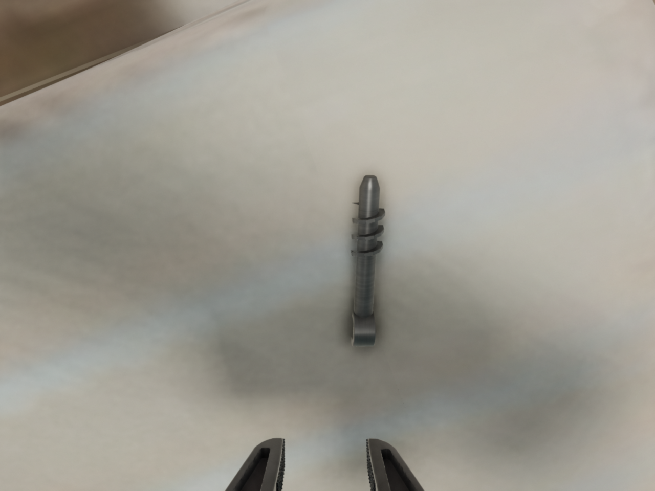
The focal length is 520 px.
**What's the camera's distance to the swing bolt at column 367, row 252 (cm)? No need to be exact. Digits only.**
18

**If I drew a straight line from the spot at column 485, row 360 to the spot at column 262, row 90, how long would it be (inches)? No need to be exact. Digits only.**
5

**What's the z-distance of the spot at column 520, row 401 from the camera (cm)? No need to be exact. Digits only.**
21

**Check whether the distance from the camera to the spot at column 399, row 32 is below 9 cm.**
No

